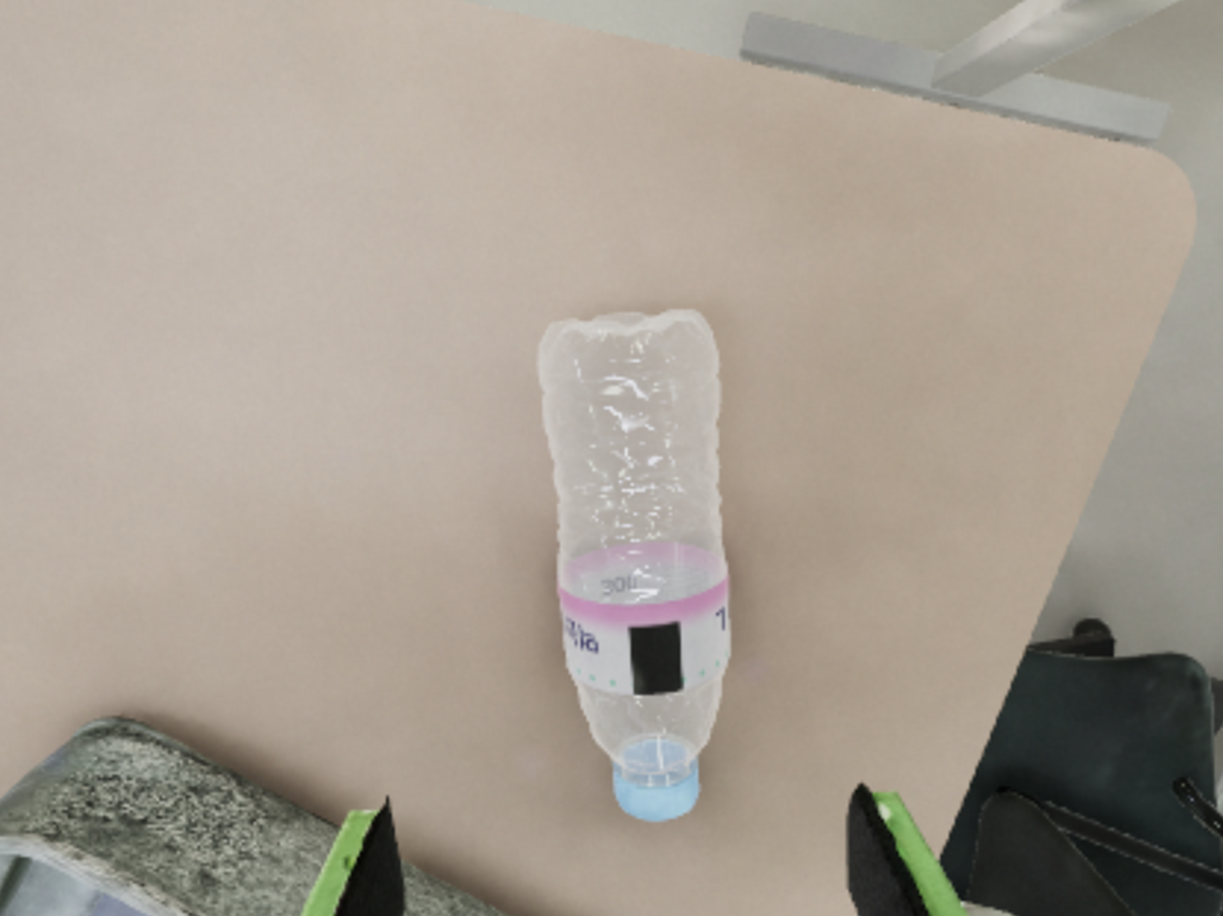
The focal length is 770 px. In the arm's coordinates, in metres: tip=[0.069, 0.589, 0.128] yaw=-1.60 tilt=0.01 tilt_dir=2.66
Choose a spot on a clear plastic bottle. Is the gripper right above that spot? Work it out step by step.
Clear plastic bottle: at (643, 617)
Spot straight below the gripper: (616, 639)
Gap right in the image ≈ 0.009 m
Gap up in the image ≈ 0.007 m
Image right, in the arm's axes = (cos(yaw), sin(yaw)) = (cos(-1.60), sin(-1.60)) = (-0.029, -1.000)
Image up, in the arm's axes = (-sin(yaw), cos(yaw)) = (1.000, -0.029)
Move = gap right × image right + gap up × image up = 0.009 × (-0.029, -1.000) + 0.007 × (1.000, -0.029) = (0.007, -0.009) m
Goal = tip + move = (0.069, 0.589) + (0.007, -0.009) = (0.076, 0.580) m
Length of the move = √(0.007² + (-0.009)²) = 0.011 m
Lined up (within 0.02 m)? 0.011 < 0.02, so yes
